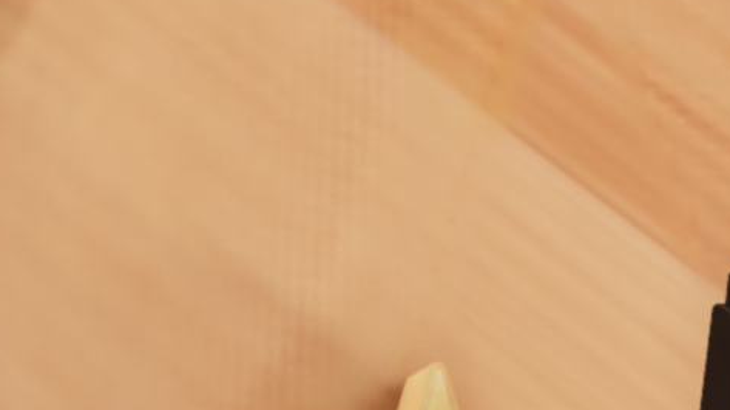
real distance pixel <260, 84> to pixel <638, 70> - 0.041 meters
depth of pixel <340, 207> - 0.170 meters
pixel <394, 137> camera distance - 0.171 meters
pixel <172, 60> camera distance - 0.171 meters
